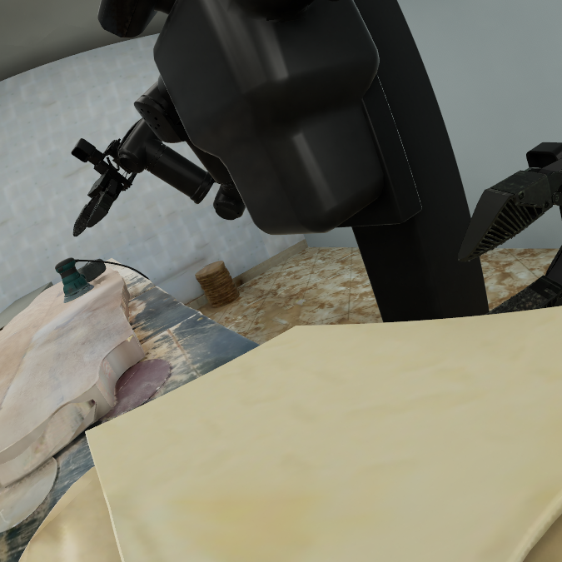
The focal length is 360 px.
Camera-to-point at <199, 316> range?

Roughly 0.566 m

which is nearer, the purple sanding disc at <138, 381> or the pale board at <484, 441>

The pale board

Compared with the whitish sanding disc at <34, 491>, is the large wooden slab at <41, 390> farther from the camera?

Yes

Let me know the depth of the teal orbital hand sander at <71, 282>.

Roughly 1.042 m

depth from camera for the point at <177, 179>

Roughly 0.782 m

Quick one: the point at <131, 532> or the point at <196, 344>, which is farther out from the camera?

The point at <196, 344>

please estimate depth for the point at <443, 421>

Roughly 0.147 m

